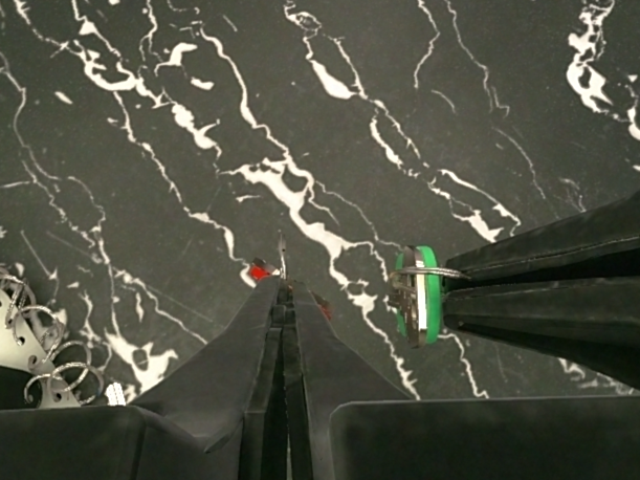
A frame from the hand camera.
Can you tell how far the spot at (270, 178) is from the camera?
(A) 144.3 centimetres
(B) 30.7 centimetres
(C) 313.0 centimetres
(D) 66.5 centimetres
Answer:
(B) 30.7 centimetres
the depth at the spot at (262, 71)?
(A) 31.7 centimetres
(B) 17.2 centimetres
Answer:
(A) 31.7 centimetres
I want to know how far the spot at (439, 213) is from the spot at (270, 178).
(A) 31.3 centimetres
(B) 15.9 centimetres
(C) 8.1 centimetres
(D) 4.1 centimetres
Answer:
(C) 8.1 centimetres
What's the depth of the spot at (274, 169) in this frame?
(A) 30.8 centimetres
(B) 7.3 centimetres
(C) 19.1 centimetres
(D) 11.8 centimetres
Answer:
(A) 30.8 centimetres
So is the spot at (30, 326) further from the camera than 12 centimetres, would you say?
(A) No
(B) Yes
Answer:
(B) Yes
